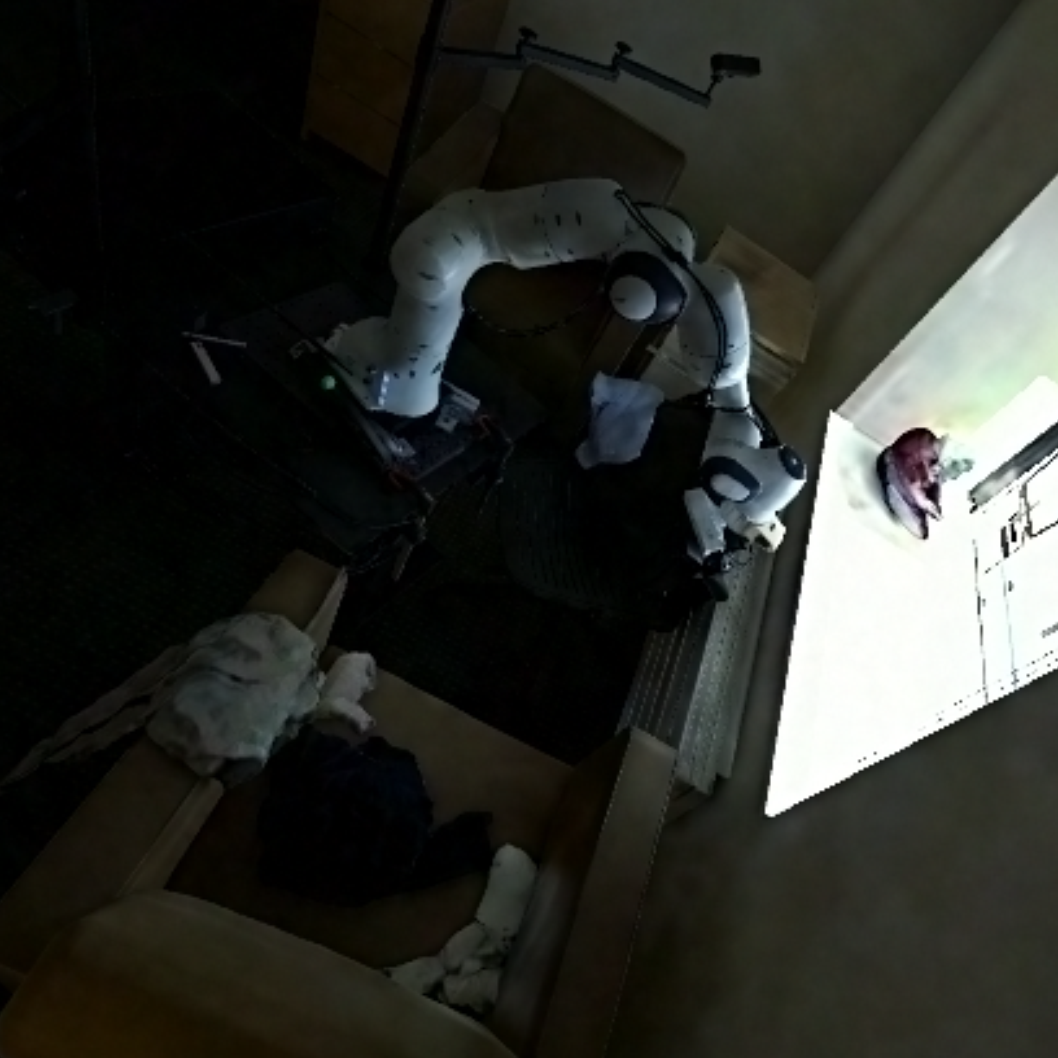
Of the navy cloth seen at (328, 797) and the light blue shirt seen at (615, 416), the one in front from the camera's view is the navy cloth.
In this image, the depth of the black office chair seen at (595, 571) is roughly 1.91 meters.
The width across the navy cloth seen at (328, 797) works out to 0.27 meters.
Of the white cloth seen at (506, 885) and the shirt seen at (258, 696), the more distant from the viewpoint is the white cloth.
